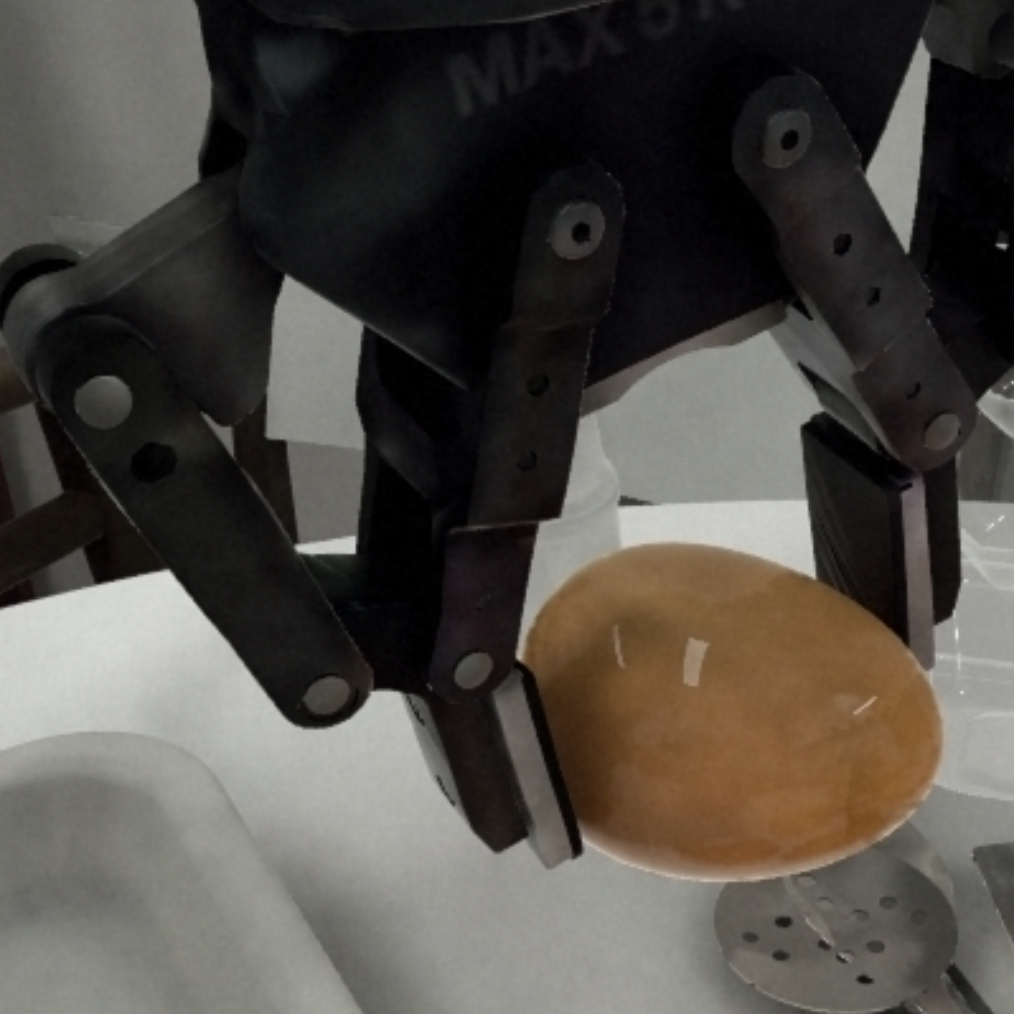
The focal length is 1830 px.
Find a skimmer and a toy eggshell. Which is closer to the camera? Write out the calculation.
Skimmer: pixel (911, 964), depth ≈ 34.5 cm
Toy eggshell: pixel (776, 761), depth ≈ 24.0 cm
Depths: 24.0 < 34.5
Closer to the camera: toy eggshell
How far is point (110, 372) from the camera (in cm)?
17.8
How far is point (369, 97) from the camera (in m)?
0.18
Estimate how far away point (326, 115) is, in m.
0.18
